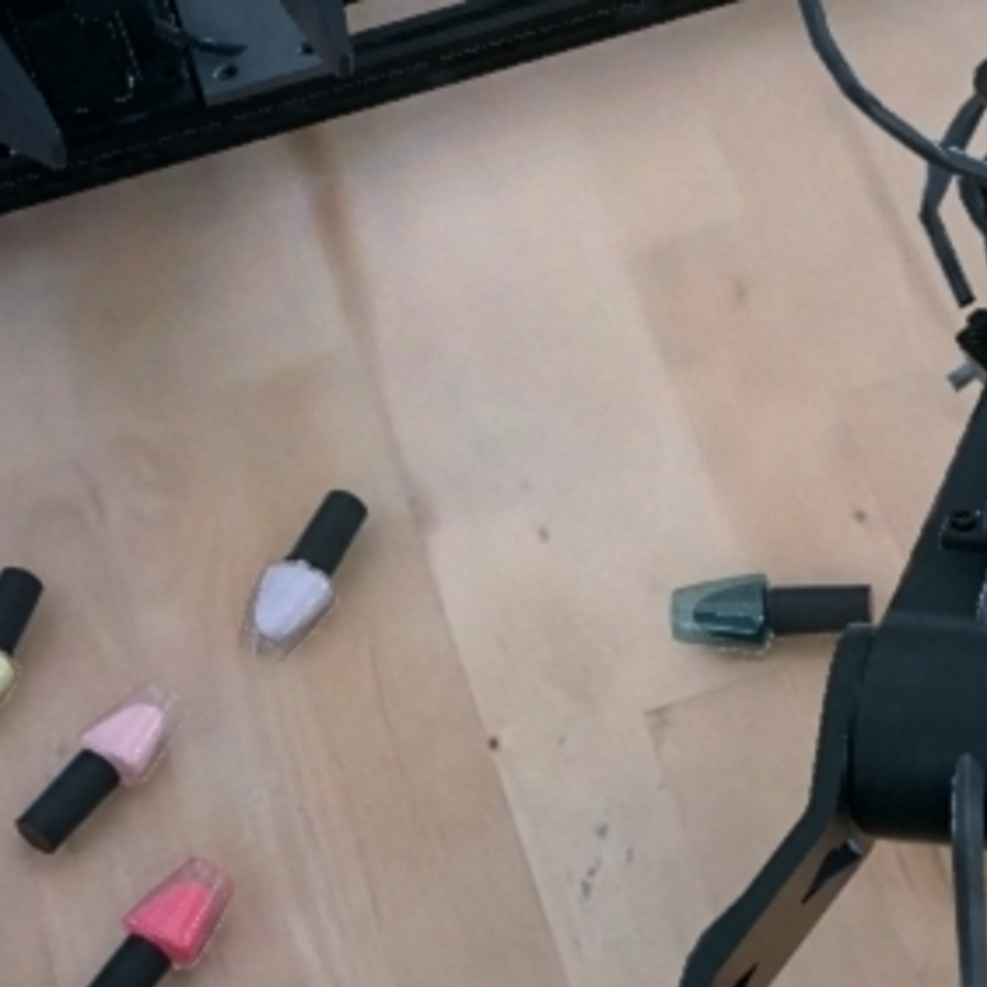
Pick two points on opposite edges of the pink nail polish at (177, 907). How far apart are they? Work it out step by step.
Real size ≈ 2.9 cm
Edge pixels: (157, 943), (206, 861)
Size in the image = √((206 - 157)² + (943 - 861)²) = 96 px
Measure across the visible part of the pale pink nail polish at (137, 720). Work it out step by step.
Real size ≈ 2.9 cm
Edge pixels: (108, 759), (164, 686)
Size in the image = √((164 - 108)² + (759 - 686)²) = 92 px
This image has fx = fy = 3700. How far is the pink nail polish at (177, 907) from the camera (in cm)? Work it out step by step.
Depth = focal length · real size / size in the image = 3700 · 2.9 / 96 = 111.8 cm
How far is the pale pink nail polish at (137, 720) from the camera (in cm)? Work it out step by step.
Depth = focal length · real size / size in the image = 3700 · 2.9 / 92 = 116.6 cm
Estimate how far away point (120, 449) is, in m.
1.221
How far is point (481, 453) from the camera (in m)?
1.207
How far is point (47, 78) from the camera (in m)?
1.268
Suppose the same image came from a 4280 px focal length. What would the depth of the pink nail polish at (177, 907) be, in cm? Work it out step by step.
Depth = focal length · real size / size in the image = 4280 · 2.9 / 96 = 129.3 cm
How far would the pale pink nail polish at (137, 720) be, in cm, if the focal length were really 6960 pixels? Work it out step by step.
Depth = focal length · real size / size in the image = 6960 · 2.9 / 92 = 219.4 cm
